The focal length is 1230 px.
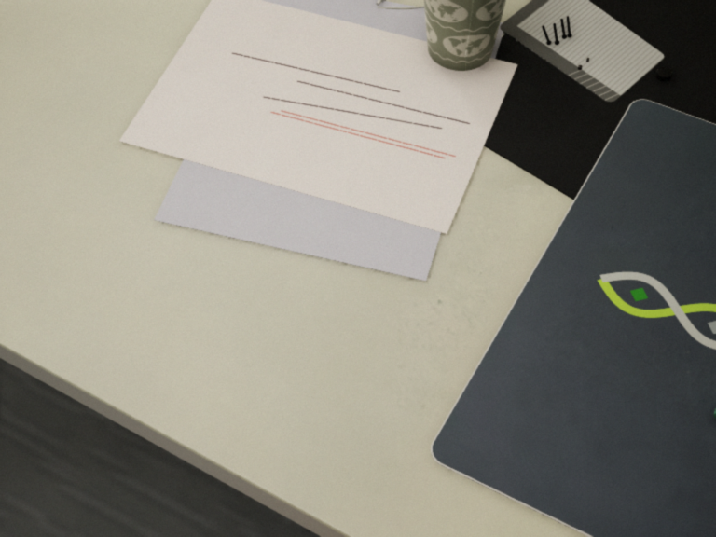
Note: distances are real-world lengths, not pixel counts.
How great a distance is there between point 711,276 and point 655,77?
8.21 inches

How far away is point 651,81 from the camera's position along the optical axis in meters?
1.03

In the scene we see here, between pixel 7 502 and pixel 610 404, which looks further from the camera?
pixel 7 502

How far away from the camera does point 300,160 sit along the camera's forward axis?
0.98 m

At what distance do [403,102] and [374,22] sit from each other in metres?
0.10

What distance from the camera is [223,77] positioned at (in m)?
1.04

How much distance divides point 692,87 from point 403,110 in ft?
0.80

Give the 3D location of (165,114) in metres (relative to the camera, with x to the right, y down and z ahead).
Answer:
(-0.159, -0.127, 1.014)

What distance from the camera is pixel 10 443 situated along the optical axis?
5.481ft

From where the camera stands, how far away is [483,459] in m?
0.82

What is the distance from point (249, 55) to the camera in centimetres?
105.4

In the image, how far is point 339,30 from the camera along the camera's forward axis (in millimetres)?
1072

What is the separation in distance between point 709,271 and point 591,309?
0.318 ft

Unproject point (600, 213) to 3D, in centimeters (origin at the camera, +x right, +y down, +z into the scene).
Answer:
(18.7, -4.3, 94.8)

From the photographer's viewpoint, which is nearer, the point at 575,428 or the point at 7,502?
the point at 575,428

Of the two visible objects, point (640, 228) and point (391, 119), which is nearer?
point (640, 228)

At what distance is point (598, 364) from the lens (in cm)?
86.6
